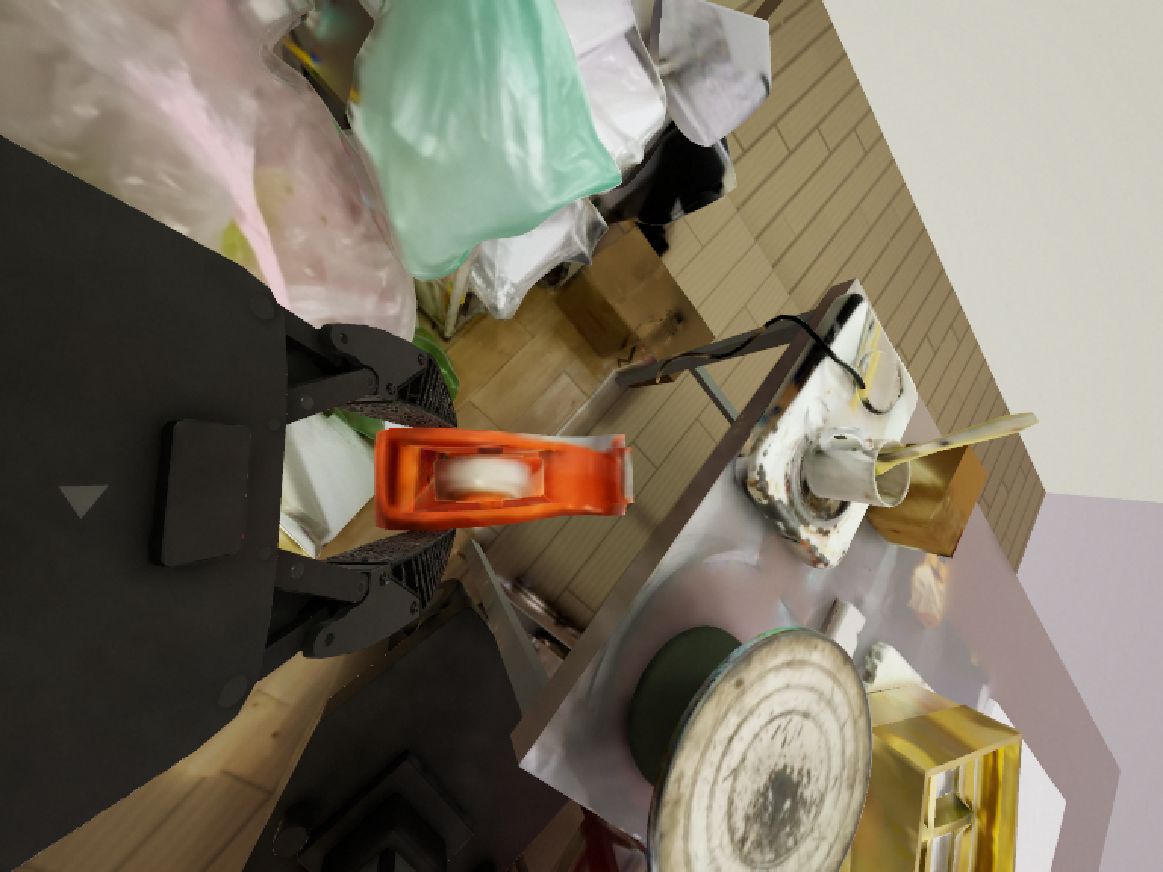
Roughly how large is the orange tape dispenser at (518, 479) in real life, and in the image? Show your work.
True span ≈ 13.0 cm
Endpoints: (374, 479), (632, 479)
Apparent span = 632 - 374 = 258 px
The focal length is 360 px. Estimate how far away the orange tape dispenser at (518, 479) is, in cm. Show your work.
Depth = focal length × true span / apparent span = 360 × 13.0 / 258 = 18.1 cm
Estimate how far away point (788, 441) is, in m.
0.467
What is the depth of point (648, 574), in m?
0.423
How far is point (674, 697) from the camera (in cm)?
40.0
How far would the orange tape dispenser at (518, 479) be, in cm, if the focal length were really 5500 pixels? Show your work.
Depth = focal length × true span / apparent span = 5500 × 13.0 / 258 = 277.1 cm
